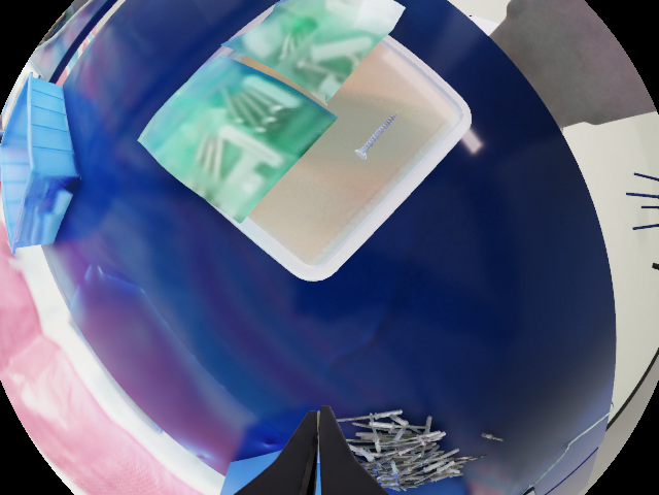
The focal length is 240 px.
Measured from the camera, is the point at (512,449) farther than the silver screw at (362,153)? Write 1 for yes and 0 for no. -> 1
Measured from the camera, is the point at (419,196) farther than the point at (221,120)? Write 1 for yes and 0 for no. -> 1
please estimate depth for the blue bin at (63,183)
Measure in m. -> Its depth is about 0.099 m.
What's the camera depth reading for the point at (236,190) (m)? -> The point at (236,190) sits about 0.088 m away.
the depth at the point at (474,135) (m)? -> Depth: 0.107 m.
Less than 0.038 m from the camera: is that where the point at (243,101) is? Write 1 for yes and 0 for no. -> 0
Checking: how far is the point at (176,54) from my camera right now (m)? -> Somewhere near 0.102 m.
